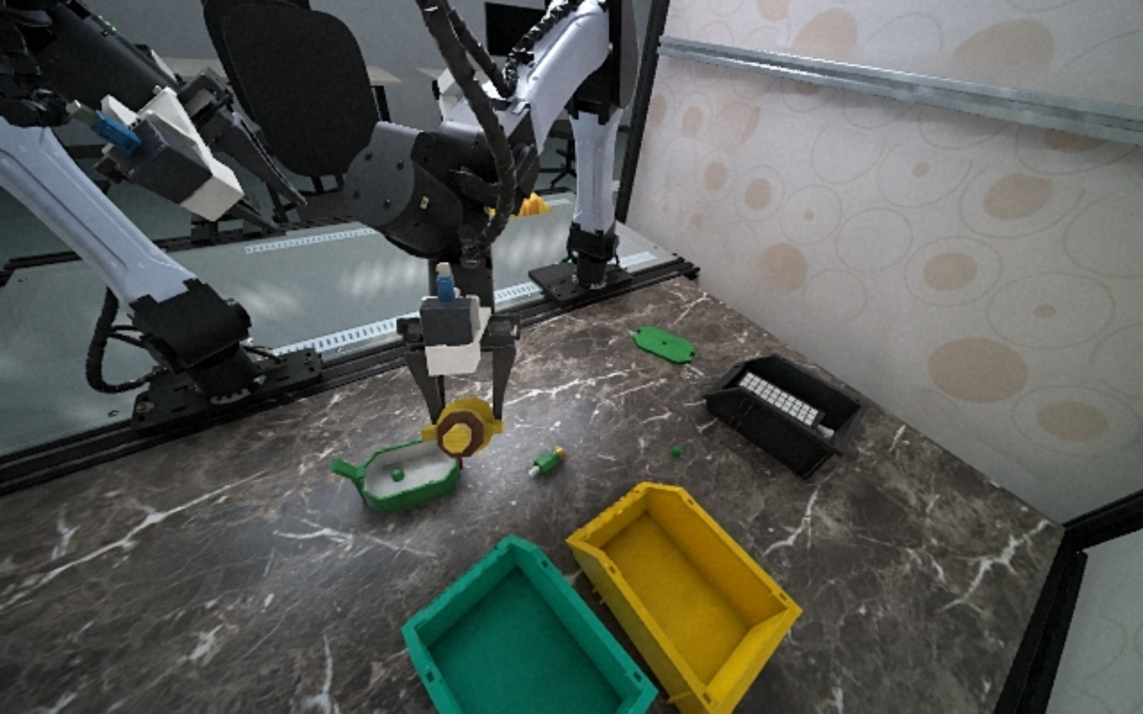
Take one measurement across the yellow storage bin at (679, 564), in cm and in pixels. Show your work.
Actual size ≈ 13.5 cm
Opposite edges: (632, 642), (735, 542)
Apparent size = √((735 - 632)² + (642 - 542)²) = 144 px
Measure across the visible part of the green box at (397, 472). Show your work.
Actual size ≈ 7.5 cm
Opposite edges: (392, 446), (406, 508)
Apparent size = √((406 - 392)² + (508 - 446)²) = 64 px
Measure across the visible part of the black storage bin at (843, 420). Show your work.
Actual size ≈ 13.8 cm
Opposite edges: (759, 447), (806, 369)
Apparent size = √((806 - 759)² + (447 - 369)²) = 91 px
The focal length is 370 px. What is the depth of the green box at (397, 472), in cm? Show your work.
Distance = focal length × actual size / apparent size = 370 × 7.5 / 64 = 43.4 cm
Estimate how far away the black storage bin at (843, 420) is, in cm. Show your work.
Distance = focal length × actual size / apparent size = 370 × 13.8 / 91 = 56.1 cm
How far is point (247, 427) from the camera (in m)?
0.481
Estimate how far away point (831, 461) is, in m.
0.531
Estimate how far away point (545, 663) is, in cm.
33.4
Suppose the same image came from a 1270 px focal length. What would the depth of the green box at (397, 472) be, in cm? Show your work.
Distance = focal length × actual size / apparent size = 1270 × 7.5 / 64 = 148.8 cm
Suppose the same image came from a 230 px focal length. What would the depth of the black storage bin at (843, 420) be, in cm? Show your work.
Distance = focal length × actual size / apparent size = 230 × 13.8 / 91 = 34.9 cm
